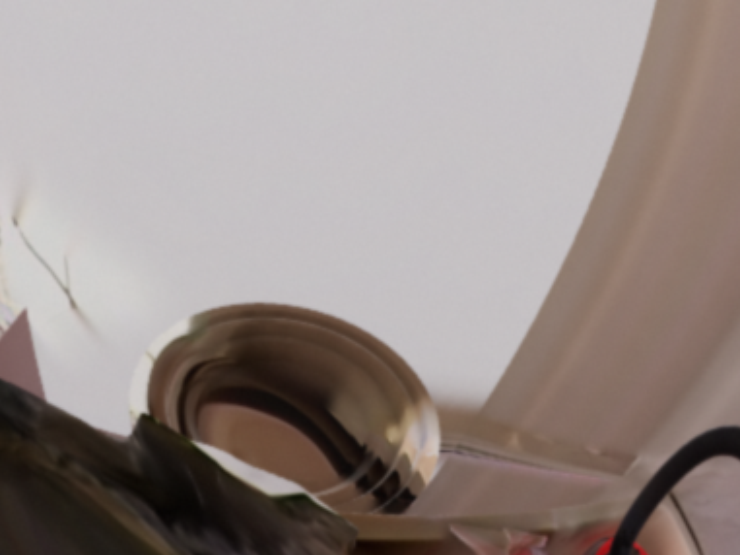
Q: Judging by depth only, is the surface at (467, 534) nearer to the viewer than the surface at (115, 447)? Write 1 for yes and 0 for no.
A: 0
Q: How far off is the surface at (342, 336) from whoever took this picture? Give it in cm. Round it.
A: 69cm
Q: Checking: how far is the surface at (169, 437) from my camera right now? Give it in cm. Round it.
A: 28cm
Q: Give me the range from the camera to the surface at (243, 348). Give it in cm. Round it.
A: 63cm
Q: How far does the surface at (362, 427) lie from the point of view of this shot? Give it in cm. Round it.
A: 60cm
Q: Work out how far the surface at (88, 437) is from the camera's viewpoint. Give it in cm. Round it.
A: 23cm
